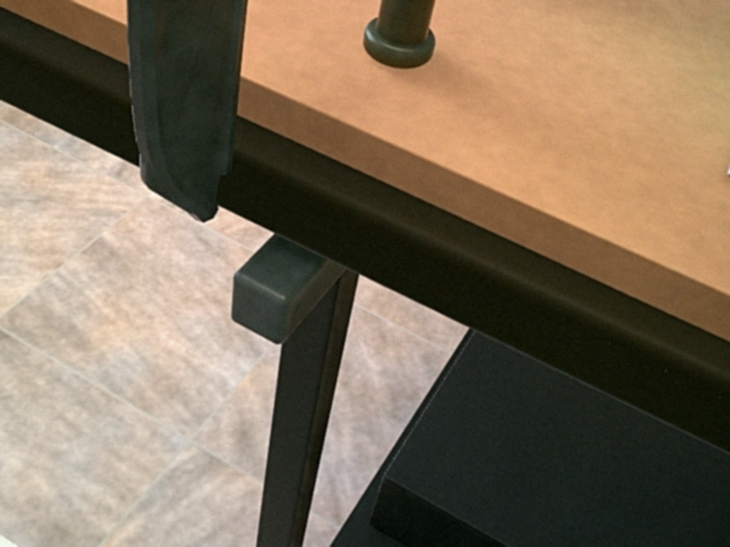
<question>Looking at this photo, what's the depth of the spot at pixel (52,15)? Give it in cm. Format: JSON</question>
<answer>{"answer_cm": 23}</answer>
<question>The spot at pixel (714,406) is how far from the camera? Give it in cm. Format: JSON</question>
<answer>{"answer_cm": 19}</answer>
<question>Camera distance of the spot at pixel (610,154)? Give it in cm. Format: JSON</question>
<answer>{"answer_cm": 21}</answer>
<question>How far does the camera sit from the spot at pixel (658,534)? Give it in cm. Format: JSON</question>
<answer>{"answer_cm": 77}</answer>
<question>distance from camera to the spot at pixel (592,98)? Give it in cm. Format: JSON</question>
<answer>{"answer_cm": 22}</answer>
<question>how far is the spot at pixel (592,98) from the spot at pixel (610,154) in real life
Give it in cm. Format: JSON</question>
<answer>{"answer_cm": 2}</answer>
